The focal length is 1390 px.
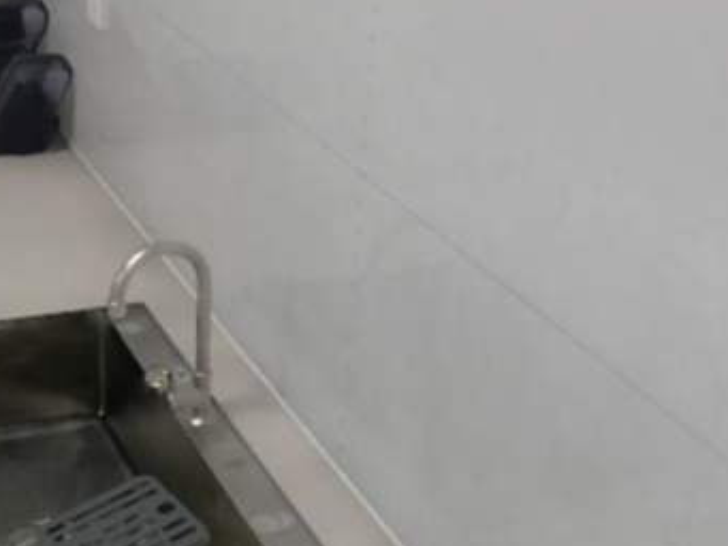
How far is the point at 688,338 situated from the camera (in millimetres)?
1098

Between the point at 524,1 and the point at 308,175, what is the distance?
54.1 cm

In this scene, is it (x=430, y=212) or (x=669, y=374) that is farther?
(x=430, y=212)

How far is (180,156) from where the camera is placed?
2.187 m

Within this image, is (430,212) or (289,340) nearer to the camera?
(430,212)

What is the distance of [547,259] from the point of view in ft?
4.157

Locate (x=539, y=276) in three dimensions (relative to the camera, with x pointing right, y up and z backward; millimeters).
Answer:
(161, -3, -1283)

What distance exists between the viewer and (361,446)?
1.687 m

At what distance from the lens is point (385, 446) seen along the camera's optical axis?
1.626 m

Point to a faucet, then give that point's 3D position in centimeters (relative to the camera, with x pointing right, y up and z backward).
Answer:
[195,395], at (-22.2, -16.1, -181.7)

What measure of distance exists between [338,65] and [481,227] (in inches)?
13.85

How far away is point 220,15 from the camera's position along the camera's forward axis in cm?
195.0

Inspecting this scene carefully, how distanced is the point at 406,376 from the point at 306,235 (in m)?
0.294

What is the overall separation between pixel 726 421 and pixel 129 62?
155.0 cm

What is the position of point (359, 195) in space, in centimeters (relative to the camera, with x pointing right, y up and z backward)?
(-0.5, 9.0, -160.9)

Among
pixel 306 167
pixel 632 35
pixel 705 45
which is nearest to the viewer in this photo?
pixel 705 45

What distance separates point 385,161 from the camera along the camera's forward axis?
5.052 ft

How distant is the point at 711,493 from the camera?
43.02 inches
